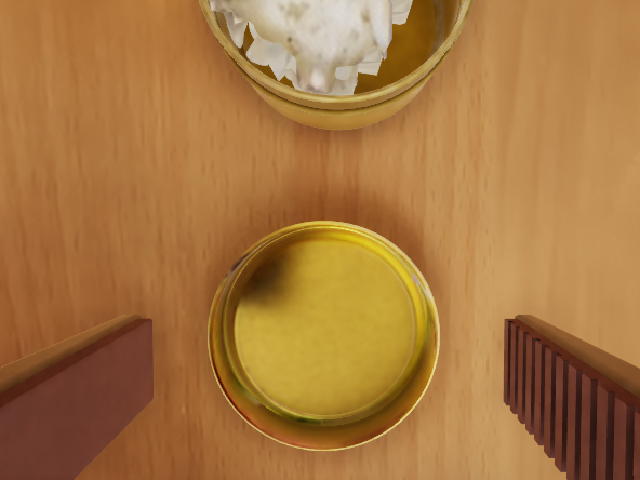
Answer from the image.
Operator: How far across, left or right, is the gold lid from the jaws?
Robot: 0.6cm to the left
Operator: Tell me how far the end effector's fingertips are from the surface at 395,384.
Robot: 3.1cm
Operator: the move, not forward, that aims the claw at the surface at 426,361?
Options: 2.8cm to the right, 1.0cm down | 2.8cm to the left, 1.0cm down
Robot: 2.8cm to the right, 1.0cm down
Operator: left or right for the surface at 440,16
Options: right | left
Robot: right
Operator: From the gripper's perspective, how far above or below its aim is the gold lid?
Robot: 1.2cm down
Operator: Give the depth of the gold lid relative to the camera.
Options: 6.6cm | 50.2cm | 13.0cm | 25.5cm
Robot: 13.0cm
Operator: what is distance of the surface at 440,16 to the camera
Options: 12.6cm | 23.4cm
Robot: 12.6cm
